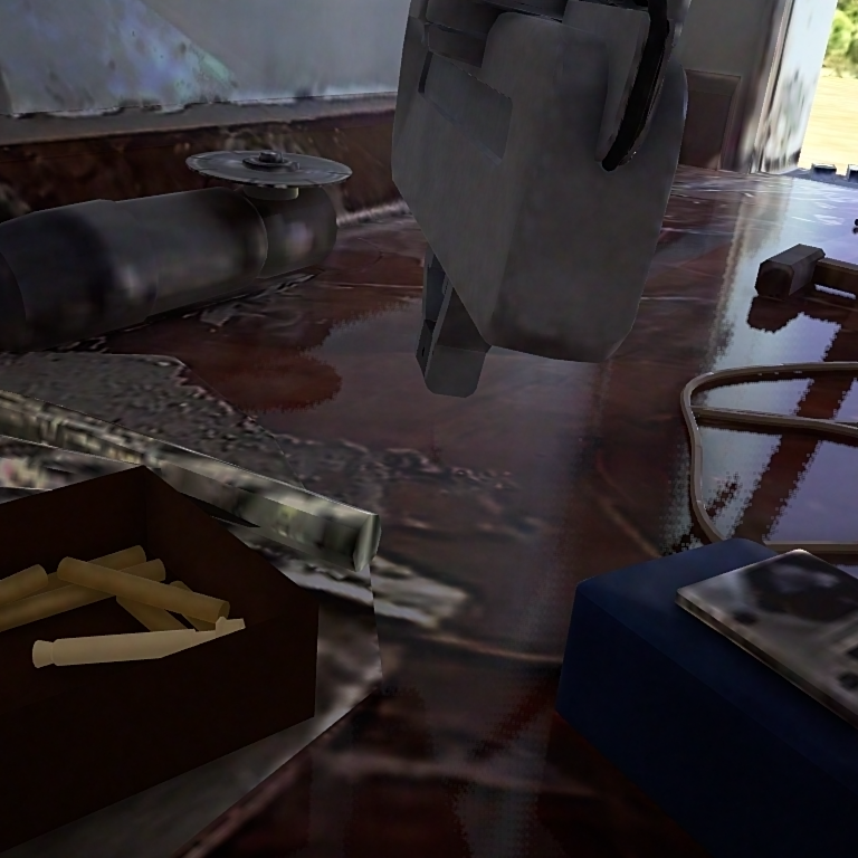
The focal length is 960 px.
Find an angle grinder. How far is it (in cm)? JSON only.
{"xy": [203, 244], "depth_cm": 62.4}
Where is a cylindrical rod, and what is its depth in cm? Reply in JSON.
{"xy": [114, 578], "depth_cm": 31.5}
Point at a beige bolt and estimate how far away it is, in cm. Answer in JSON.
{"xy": [142, 644], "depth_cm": 29.2}
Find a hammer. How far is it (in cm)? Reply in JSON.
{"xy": [783, 275], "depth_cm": 77.7}
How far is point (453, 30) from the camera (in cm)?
27.9
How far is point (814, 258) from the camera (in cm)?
81.8
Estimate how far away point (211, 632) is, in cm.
29.4
